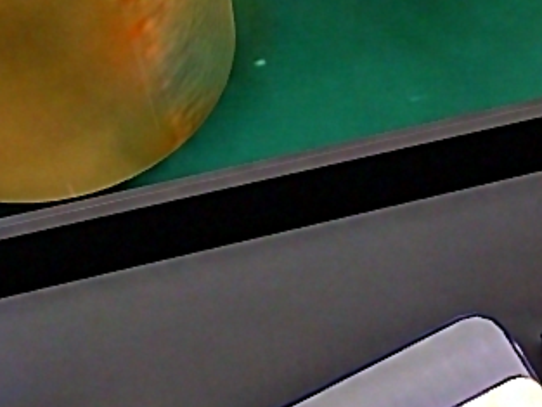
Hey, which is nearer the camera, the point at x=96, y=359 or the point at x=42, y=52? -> I'd say the point at x=96, y=359.
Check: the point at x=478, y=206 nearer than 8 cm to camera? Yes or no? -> No.
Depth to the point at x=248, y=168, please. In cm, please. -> About 16.3 cm.
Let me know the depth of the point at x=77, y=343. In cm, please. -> Somewhere near 16.0 cm.
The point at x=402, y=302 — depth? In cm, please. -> It's 15.8 cm away.
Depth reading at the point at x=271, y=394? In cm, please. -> It's 15.3 cm away.
